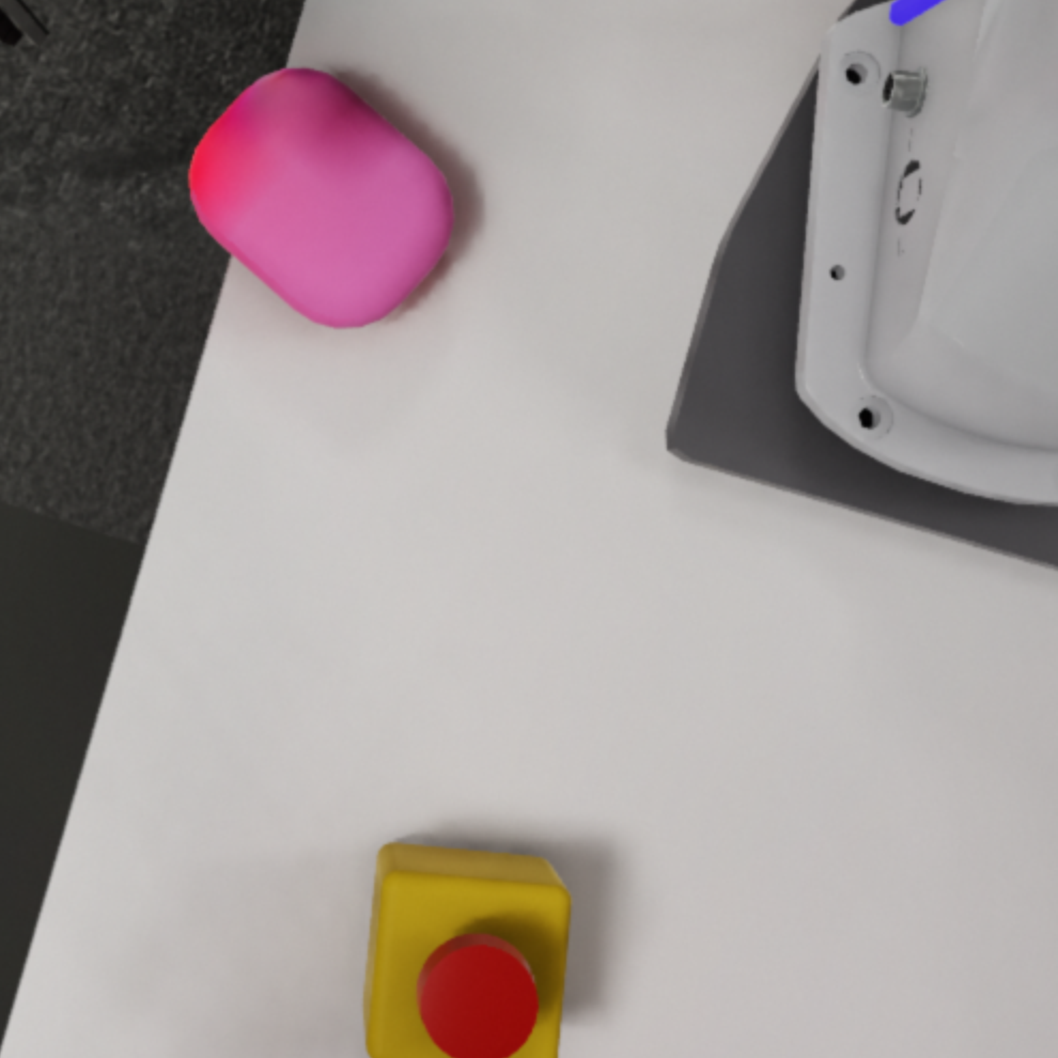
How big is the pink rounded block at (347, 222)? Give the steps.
True span ≈ 10.1 cm
Edges: (224, 111), (418, 285)
Span in pixels = √((418 - 224)² + (285 - 111)²) = 261 px
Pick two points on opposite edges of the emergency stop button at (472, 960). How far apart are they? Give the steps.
True span ≈ 7.3 cm
Edges: (367, 951), (565, 969)
Span in pixels = √((565 - 367)² + (969 - 951)²) = 199 px
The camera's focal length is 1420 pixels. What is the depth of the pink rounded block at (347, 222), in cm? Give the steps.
Distance = focal length · true span / span in pixels = 1420 · 10.1 / 261 = 55.0 cm
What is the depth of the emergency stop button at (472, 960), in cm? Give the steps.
Distance = focal length · true span / span in pixels = 1420 · 7.3 / 199 = 52.1 cm
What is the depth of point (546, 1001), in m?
0.511
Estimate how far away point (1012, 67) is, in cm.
45.9
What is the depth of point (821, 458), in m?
0.562
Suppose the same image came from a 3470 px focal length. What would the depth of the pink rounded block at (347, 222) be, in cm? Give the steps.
Distance = focal length · true span / span in pixels = 3470 · 10.1 / 261 = 134.3 cm
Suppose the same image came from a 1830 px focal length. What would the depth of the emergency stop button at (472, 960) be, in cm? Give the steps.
Distance = focal length · true span / span in pixels = 1830 · 7.3 / 199 = 67.1 cm
